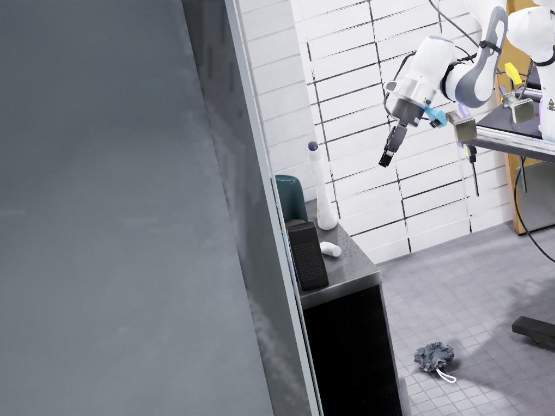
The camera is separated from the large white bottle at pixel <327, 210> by 15 ft.
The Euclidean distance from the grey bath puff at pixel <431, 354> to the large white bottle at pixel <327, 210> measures 4 ft.
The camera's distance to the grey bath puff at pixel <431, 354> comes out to 18 ft.
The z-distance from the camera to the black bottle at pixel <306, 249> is 14 ft.
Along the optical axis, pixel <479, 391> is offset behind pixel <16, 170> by 3 ft.
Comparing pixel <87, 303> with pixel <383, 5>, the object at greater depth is pixel <383, 5>.
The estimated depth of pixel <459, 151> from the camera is 20 ft.
